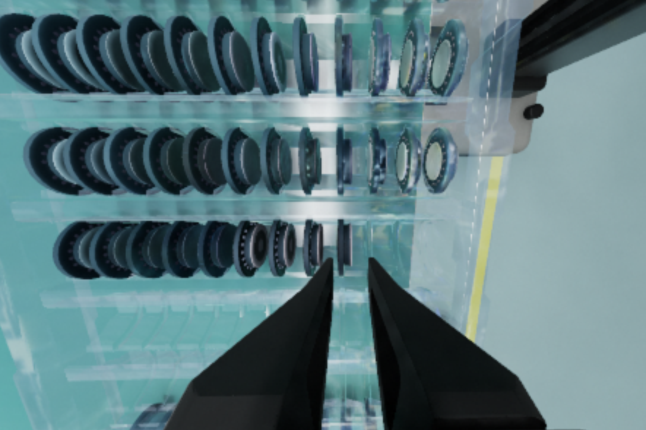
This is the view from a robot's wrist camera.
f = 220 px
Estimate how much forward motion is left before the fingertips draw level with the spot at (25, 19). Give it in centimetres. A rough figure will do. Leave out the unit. 5
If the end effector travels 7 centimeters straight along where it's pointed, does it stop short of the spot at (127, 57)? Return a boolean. False
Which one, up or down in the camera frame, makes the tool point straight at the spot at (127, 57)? up
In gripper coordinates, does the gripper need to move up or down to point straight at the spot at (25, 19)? up
